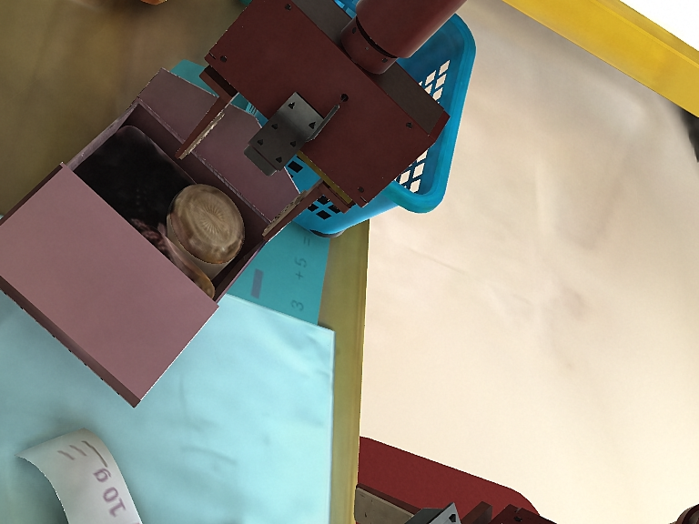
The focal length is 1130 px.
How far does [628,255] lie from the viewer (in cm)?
254.6

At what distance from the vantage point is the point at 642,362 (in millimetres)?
2395

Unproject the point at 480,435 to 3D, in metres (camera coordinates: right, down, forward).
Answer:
(0.233, 0.310, 2.025)

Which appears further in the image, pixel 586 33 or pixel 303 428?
pixel 586 33

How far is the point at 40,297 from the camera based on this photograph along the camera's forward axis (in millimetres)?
733

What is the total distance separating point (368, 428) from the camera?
1885mm

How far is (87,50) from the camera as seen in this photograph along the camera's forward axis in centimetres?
91.7

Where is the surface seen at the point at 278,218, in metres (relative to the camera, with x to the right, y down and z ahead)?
(-0.049, -0.030, 0.784)

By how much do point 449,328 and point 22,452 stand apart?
1434mm

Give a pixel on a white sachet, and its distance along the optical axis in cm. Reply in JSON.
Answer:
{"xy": [79, 458], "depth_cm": 71.6}

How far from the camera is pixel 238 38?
712 mm

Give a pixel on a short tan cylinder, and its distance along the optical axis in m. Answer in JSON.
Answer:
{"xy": [217, 218], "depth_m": 0.839}

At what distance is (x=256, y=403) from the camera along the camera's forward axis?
0.853 metres

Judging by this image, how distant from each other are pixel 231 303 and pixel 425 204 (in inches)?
6.66

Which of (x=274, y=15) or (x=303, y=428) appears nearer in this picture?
(x=274, y=15)

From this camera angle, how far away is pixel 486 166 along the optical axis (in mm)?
2394

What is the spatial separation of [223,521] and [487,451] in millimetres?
1280

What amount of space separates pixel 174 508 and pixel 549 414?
147.3cm

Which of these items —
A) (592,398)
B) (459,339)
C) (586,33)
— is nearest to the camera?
(459,339)
